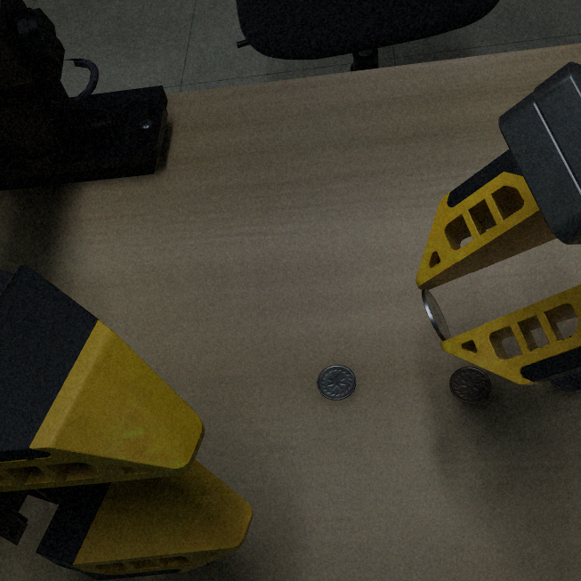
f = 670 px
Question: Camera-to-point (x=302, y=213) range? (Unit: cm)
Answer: 51

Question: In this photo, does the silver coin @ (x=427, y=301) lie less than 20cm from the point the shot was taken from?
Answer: no

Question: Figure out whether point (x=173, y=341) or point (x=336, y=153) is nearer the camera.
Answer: point (x=173, y=341)

